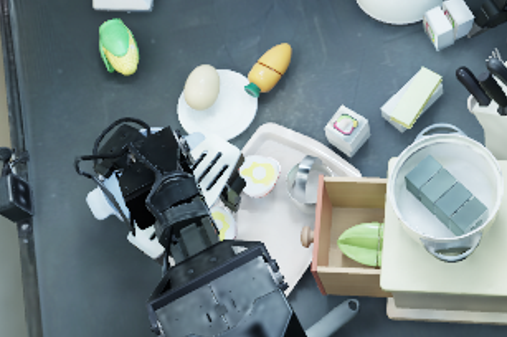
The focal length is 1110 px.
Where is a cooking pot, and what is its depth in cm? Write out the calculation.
Position in the image: (481, 179)
Opposite edges: (409, 235), (485, 147)
Span in pixels = sqrt((485 - 409)^2 + (235 - 147)^2) = 116 px
True span ≈ 11.9 cm
Distance from the camera = focal length * true span / span in pixels = 1110 * 11.9 / 116 = 113.9 cm
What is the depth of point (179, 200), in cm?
96.6
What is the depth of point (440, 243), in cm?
110.7
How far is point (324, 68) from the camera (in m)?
1.387
